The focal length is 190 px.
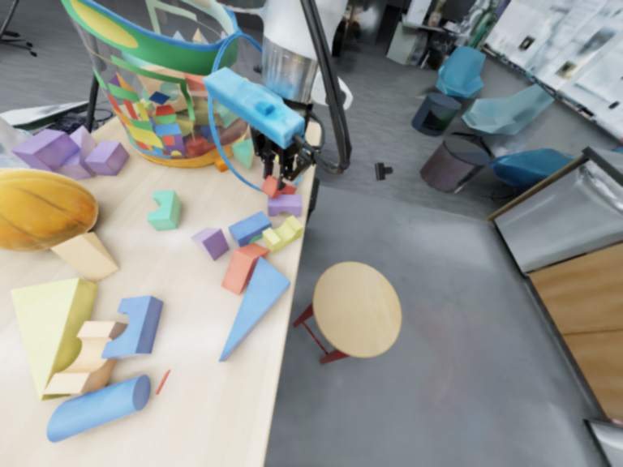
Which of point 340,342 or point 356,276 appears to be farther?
point 356,276

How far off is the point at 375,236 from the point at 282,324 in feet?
5.108

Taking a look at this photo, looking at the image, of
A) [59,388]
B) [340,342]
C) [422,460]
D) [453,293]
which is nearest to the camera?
[59,388]

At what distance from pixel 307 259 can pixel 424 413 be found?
1156mm

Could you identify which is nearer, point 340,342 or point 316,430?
point 340,342

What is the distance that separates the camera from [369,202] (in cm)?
196.9

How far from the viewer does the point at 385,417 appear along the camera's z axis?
1051 mm

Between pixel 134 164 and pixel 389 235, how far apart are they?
69.08 inches

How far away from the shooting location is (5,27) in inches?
22.92

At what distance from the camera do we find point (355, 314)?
0.669 metres

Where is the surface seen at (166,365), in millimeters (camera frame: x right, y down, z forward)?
(-207, 189, 271)

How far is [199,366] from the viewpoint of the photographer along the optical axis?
27.6 centimetres

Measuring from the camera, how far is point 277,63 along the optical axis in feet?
0.740

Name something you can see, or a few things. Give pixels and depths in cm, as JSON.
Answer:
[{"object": "stool", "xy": [345, 310], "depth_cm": 67.0}, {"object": "blue wedge block", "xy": [266, 285], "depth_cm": 31.7}, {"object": "yellow building block", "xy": [58, 312], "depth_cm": 25.5}, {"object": "blue arch block", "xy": [143, 343], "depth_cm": 26.0}, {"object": "blue cylinder block", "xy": [119, 406], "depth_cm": 21.8}, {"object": "small red block", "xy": [273, 194], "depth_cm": 40.2}]

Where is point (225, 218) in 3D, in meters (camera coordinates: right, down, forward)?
(-0.189, -0.033, 0.419)

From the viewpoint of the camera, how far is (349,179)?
2.122m

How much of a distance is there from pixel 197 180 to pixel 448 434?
1.721 m

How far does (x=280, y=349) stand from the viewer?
302 millimetres
